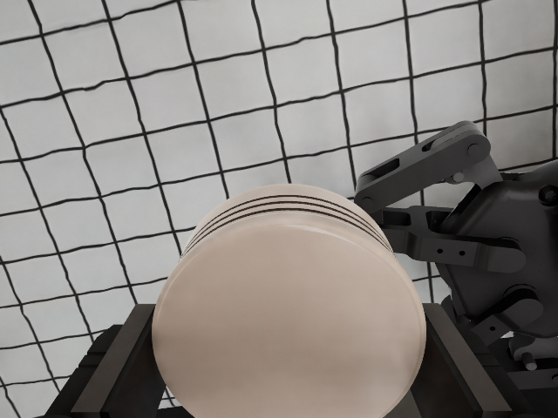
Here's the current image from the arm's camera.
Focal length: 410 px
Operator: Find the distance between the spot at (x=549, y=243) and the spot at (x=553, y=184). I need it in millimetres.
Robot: That's roughly 26mm.
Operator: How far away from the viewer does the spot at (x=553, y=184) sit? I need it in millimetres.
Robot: 162mm from the camera.
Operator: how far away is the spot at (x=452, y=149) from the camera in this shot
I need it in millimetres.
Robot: Its depth is about 164mm.
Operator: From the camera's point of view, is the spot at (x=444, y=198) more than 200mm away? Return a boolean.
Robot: true
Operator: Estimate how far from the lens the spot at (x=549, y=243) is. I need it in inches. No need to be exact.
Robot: 7in, roughly.
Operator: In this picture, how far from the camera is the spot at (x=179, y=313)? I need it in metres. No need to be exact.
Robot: 0.09m.
